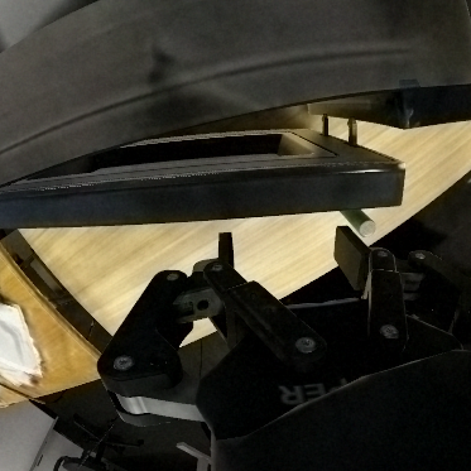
which way to nudge the arm for the point at column 200, row 229, left or right
left
Are the gripper and the point at column 283, row 178 aligned to within 5 centimeters?
yes
fingertips to the point at column 200, row 229, forward component along the gripper's axis only in cm? A rough figure will do. Number only.
28
